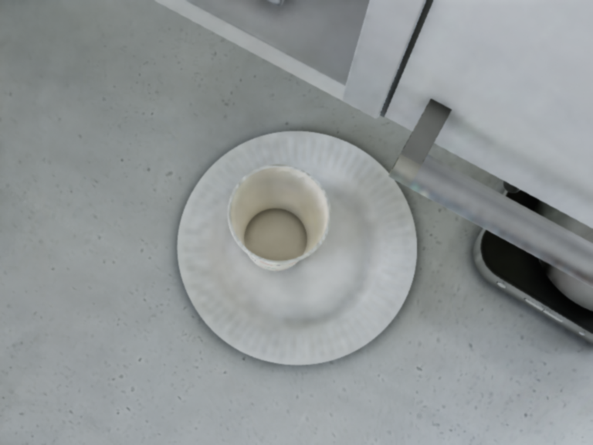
depth of the point at (227,114)
Use millimeters. Number only.
980
depth of the point at (81,104)
Use millimeters. Number only.
975
depth of the point at (559,49)
Use millimeters. Number only.
330
depth of the point at (99,290)
Use millimeters. Number only.
935
depth of the point at (354,316)
Use millimeters. Number only.
928
depth of the point at (215,433)
Use millimeters. Number only.
911
